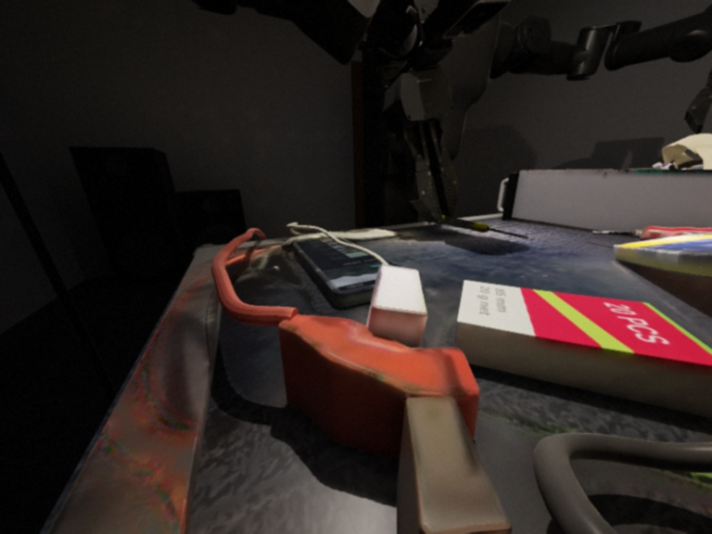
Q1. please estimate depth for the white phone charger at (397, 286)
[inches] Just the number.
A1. 4.7

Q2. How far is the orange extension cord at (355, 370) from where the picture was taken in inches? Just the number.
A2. 3.1

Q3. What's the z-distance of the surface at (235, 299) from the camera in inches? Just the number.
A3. 4.5

